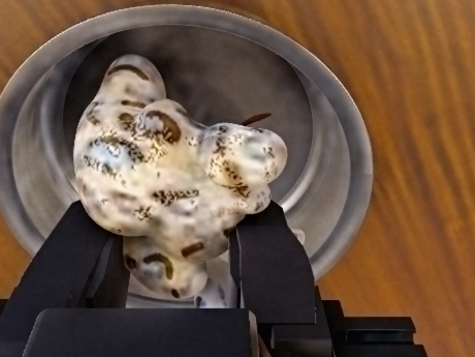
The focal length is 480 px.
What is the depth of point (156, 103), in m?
0.105
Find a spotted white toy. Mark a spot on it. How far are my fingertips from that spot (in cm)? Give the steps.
Where the fingertips would meet: pixel (179, 223), depth ≈ 13.4 cm
Spotted white toy: pixel (156, 209), depth ≈ 10.5 cm
Forward = object depth − fingertip depth = 10.5 − 13.4 = -2.9 cm
Right of the fingertips ≈ -0.3 cm
Down from the fingertips ≈ -0.7 cm
Straight-line distance = √(forward² + right² + down²) = √((-2.9)² + (-0.3)² + (-0.7)²) = 3.0 cm
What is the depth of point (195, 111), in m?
0.146
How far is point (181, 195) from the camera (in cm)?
10.8
